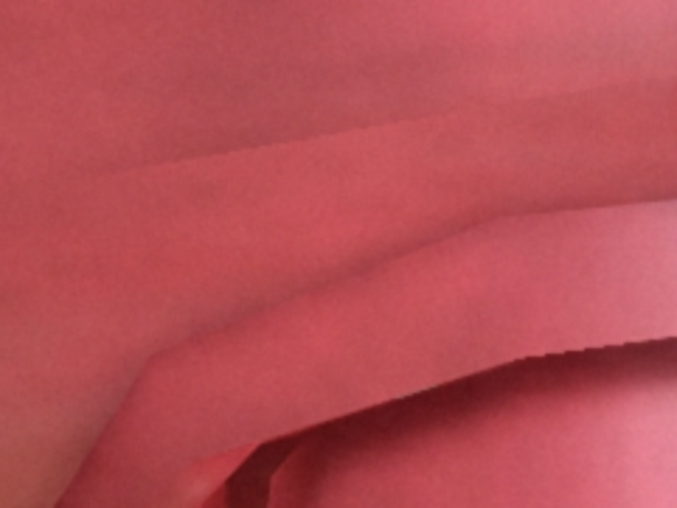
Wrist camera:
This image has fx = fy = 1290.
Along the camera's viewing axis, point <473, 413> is 3.7 inches out.
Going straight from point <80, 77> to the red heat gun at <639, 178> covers 1.7 inches.
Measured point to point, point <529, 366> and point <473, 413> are 0.2 inches apart.
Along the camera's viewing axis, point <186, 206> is 3.9 inches out.
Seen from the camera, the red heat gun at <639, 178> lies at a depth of 4.0 inches.
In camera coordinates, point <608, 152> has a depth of 4.0 inches.
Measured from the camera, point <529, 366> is 3.7 inches away.
